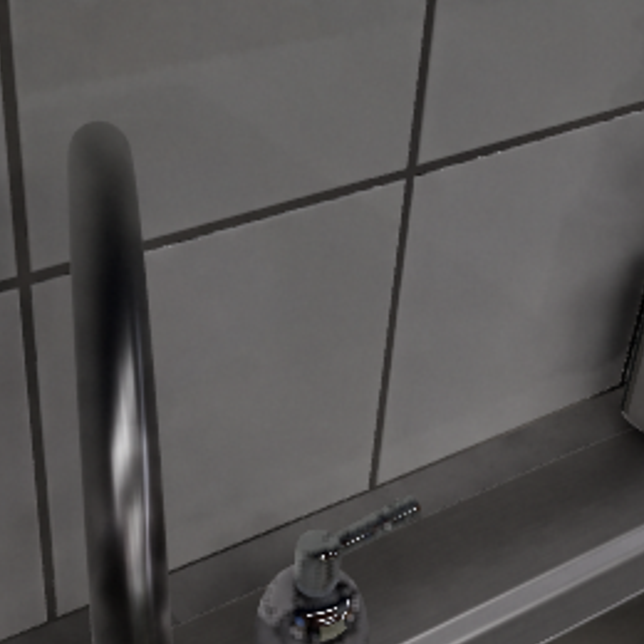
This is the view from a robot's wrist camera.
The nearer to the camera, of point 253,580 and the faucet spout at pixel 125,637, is the faucet spout at pixel 125,637.
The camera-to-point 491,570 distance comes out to 65.4 centimetres.
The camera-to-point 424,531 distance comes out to 67.6 centimetres.
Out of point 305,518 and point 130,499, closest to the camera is point 130,499.
